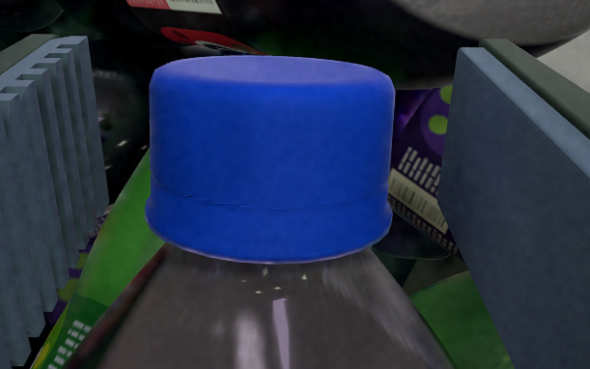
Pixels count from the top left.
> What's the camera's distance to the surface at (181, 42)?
0.285 meters
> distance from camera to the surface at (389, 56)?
0.172 meters
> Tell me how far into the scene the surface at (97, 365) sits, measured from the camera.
0.073 meters
